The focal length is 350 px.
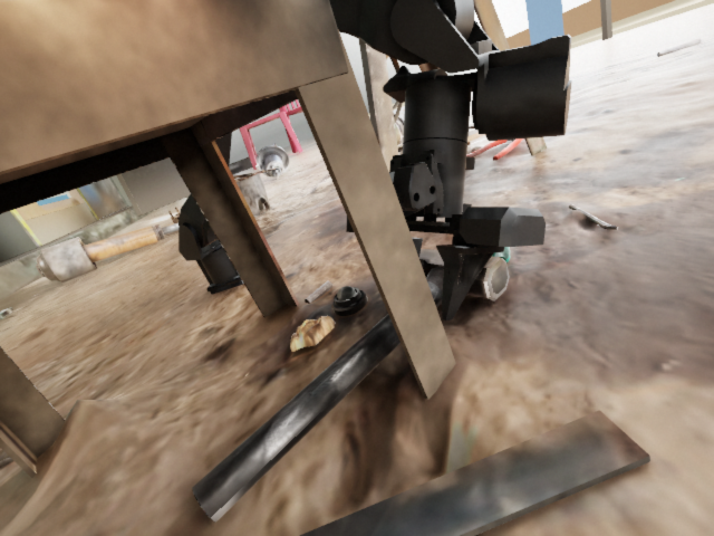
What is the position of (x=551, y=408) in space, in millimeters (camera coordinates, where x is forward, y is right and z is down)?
(221, 121, 87)

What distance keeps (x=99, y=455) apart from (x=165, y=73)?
31.5 cm

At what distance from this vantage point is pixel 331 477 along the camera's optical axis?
0.252 metres

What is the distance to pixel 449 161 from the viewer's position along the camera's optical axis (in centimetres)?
29.5

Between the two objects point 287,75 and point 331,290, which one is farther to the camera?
point 331,290

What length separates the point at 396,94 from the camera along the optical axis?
0.324 m

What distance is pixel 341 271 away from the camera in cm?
51.9

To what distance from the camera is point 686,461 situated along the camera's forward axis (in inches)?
6.66

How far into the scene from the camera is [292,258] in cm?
64.9

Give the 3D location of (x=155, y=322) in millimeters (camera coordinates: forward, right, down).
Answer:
(598, -340, 91)

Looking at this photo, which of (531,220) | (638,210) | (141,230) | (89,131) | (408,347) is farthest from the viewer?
(141,230)

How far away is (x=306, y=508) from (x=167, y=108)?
24.0cm

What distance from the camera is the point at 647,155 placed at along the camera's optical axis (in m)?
0.518

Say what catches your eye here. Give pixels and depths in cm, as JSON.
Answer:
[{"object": "flat steel bar", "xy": [536, 459], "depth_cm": 18.9}, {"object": "hammer", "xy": [295, 418], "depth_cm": 25.3}, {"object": "grey cylinder", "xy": [73, 262], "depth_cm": 130.0}, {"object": "orange shaft", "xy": [122, 246], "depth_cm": 140.5}]

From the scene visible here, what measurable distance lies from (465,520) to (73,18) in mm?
262

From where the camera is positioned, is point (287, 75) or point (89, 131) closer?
point (89, 131)

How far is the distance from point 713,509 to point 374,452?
179mm

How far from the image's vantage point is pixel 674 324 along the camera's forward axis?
243 millimetres
